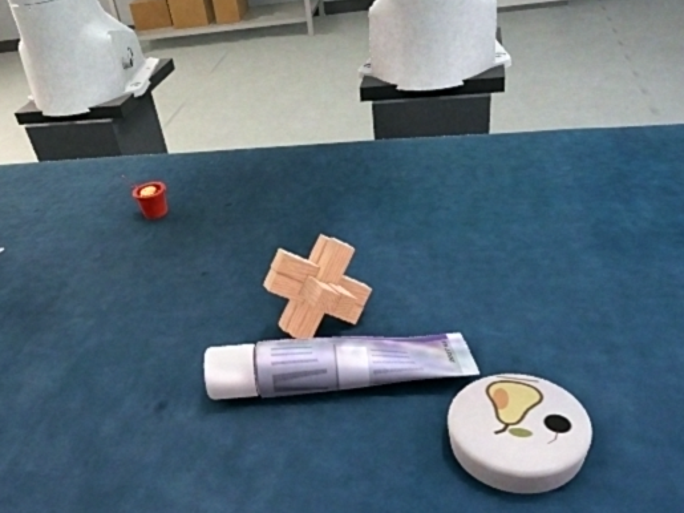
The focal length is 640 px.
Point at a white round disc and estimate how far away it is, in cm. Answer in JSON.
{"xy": [531, 453], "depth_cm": 32.1}
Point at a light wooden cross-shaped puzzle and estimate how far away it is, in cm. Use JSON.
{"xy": [307, 285], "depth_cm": 41.8}
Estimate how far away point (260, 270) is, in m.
0.526
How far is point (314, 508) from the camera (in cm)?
33.8
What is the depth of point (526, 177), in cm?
58.1
